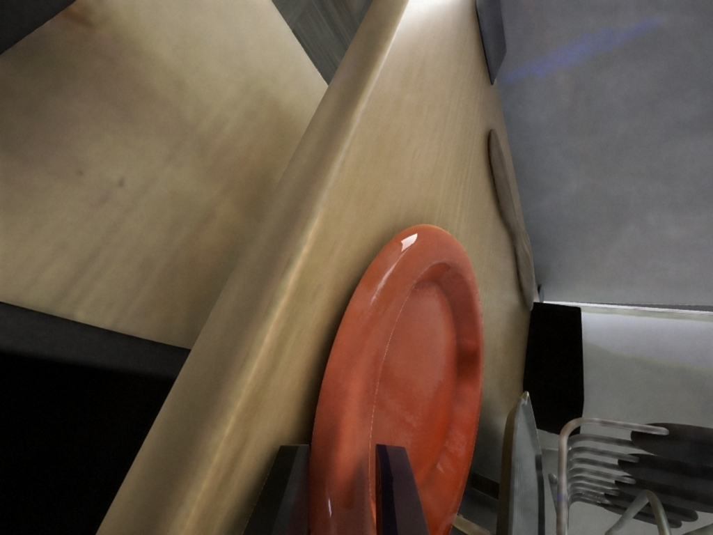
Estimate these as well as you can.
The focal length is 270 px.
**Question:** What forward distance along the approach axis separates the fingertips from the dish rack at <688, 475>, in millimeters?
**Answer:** 93 millimeters

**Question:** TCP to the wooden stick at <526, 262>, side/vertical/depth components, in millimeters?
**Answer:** right by 224 millimeters; up by 52 millimeters; forward by 293 millimeters

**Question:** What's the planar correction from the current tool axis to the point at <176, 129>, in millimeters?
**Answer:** left by 148 millimeters; up by 163 millimeters

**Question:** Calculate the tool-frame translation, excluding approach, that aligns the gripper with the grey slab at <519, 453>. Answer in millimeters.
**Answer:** right by 125 millimeters; down by 91 millimeters

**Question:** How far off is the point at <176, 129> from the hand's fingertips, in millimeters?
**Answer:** 276 millimeters

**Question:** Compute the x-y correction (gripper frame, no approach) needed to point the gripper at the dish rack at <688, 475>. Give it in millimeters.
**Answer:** right by 196 millimeters; down by 71 millimeters

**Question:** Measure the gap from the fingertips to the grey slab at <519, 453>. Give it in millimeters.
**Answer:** 208 millimeters

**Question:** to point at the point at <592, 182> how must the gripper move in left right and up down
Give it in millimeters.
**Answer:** right by 291 millimeters; up by 151 millimeters

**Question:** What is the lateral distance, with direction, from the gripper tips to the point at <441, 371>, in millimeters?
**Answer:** right by 45 millimeters

